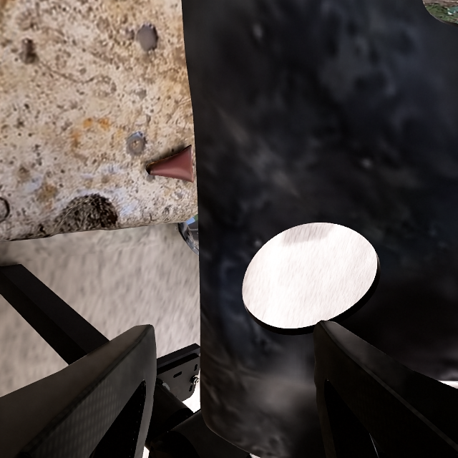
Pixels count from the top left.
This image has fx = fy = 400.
How far left or right should I steer the arm to line up with the reddish triangular wedge?
A. right: 5 cm
B. left: 5 cm
B
Is pixel [441, 49] within a radius of 4 cm around the gripper fingertips?
A. No
B. Yes
A
Would a move to the left bring the gripper in line with pixel [98, 54]?
A. No
B. Yes
B
What lateral offset separates pixel [417, 5] from the gripper's fingertips?
A. right: 5 cm
B. left: 5 cm
A
How much does the wrist need to advance for the fingertips to be even with the reddish triangular wedge?
A. 33 cm
B. 300 cm
C. 144 cm
D. 69 cm
A
Moving forward 1 cm along where it's aimed, does the hand stay short of pixel [417, 5]?
A. No
B. Yes
B
How far is pixel [98, 54] from me, looking through this camera?
A. 68 cm
B. 16 cm
C. 33 cm
C
